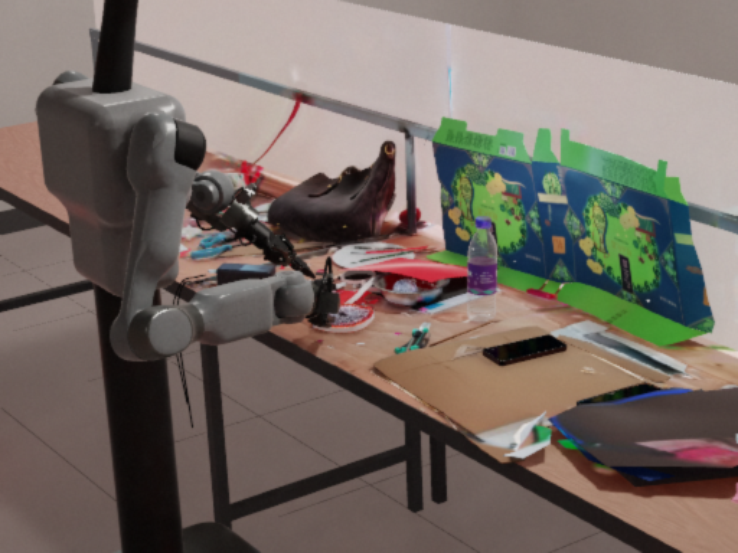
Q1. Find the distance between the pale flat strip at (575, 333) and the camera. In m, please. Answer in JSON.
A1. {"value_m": 3.37}

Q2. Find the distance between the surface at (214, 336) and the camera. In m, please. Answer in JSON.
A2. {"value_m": 2.93}

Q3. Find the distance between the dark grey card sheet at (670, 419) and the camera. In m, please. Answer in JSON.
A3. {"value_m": 2.89}

